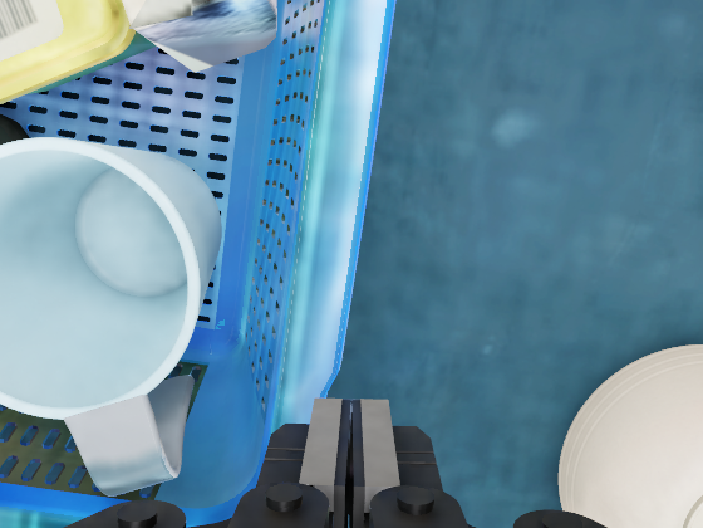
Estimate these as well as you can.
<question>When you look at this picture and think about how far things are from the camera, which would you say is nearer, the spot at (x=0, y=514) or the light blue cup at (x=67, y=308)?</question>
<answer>The spot at (x=0, y=514)</answer>
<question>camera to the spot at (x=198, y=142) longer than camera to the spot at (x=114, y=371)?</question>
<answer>Yes</answer>
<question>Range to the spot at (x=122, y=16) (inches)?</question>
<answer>Around 9.8 inches</answer>
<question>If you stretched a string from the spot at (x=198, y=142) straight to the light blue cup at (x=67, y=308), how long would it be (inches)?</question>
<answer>Around 3.2 inches</answer>
